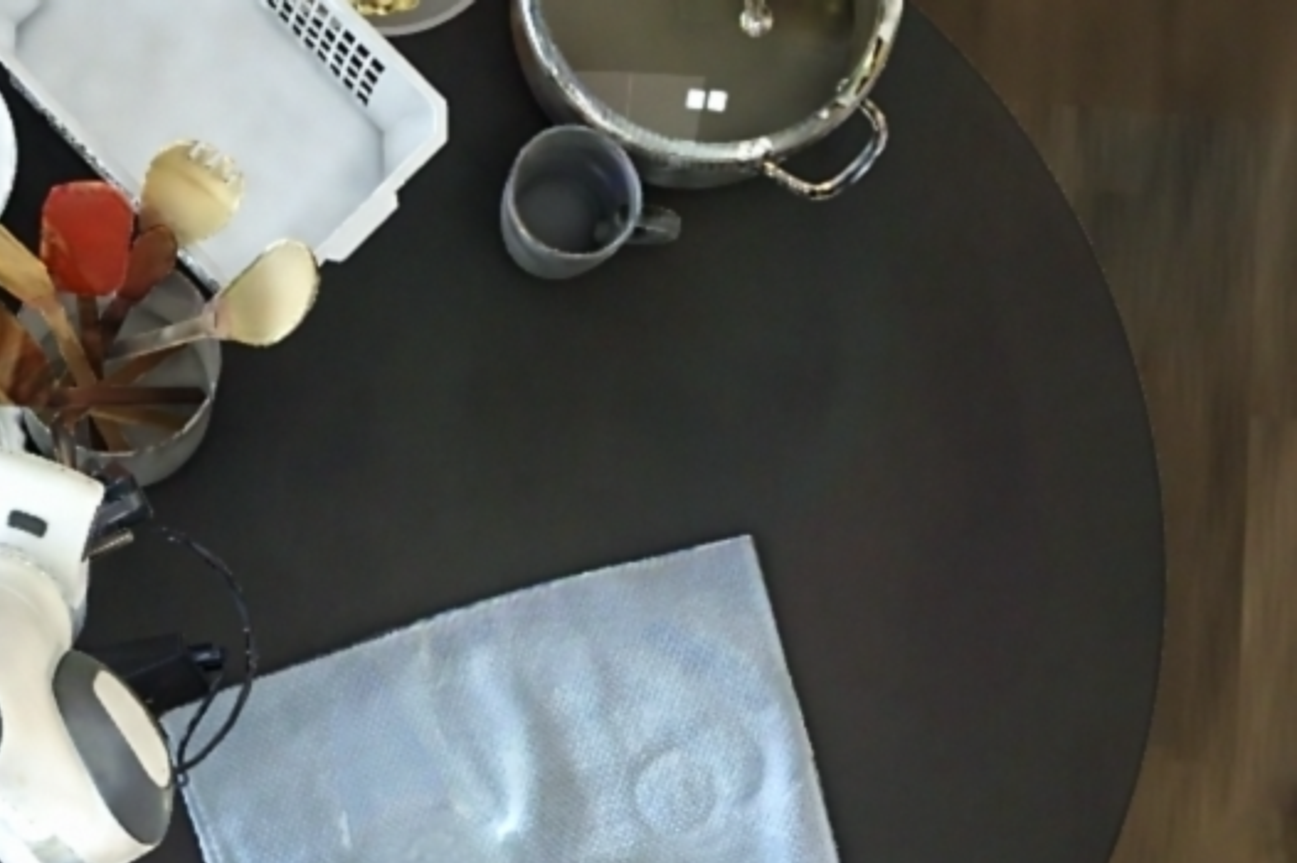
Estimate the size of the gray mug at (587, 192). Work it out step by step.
Physical size ~ 9.5 cm
Edges: (501, 224), (635, 175)
Size in pixels = sqrt((635 - 501)**2 + (224 - 175)**2) = 143 px
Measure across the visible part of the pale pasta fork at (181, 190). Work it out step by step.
Physical size ~ 5.7 cm
Edges: (145, 176), (233, 212)
Size in pixels = sqrt((233 - 145)**2 + (212 - 176)**2) = 95 px
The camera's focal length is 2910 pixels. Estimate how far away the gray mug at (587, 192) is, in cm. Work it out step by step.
Distance from the camera = focal length * physical size / size in pixels = 2910 * 9.5 / 143 = 193.3 cm
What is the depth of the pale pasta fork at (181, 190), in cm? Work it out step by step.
Distance from the camera = focal length * physical size / size in pixels = 2910 * 5.7 / 95 = 174.6 cm
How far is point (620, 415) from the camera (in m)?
2.010
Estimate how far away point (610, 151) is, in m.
1.924
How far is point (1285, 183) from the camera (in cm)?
288.6
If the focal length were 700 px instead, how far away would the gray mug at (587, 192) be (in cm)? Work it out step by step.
Distance from the camera = focal length * physical size / size in pixels = 700 * 9.5 / 143 = 46.5 cm
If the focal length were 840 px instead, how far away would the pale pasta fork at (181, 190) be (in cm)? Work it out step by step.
Distance from the camera = focal length * physical size / size in pixels = 840 * 5.7 / 95 = 50.4 cm
